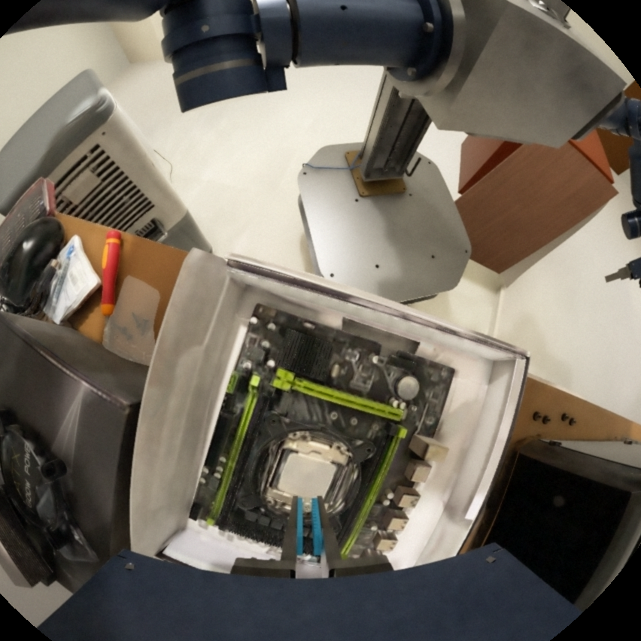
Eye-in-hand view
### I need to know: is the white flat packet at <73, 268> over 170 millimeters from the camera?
Yes

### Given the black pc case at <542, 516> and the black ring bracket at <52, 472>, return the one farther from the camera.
The black pc case is further away.

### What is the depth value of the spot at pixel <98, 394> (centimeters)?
Close to 12.6 centimeters.

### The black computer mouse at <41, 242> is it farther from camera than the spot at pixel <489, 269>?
No

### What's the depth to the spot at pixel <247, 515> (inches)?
The depth is 7.7 inches.

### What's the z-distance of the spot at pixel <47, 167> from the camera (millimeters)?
It's 300 millimeters away.

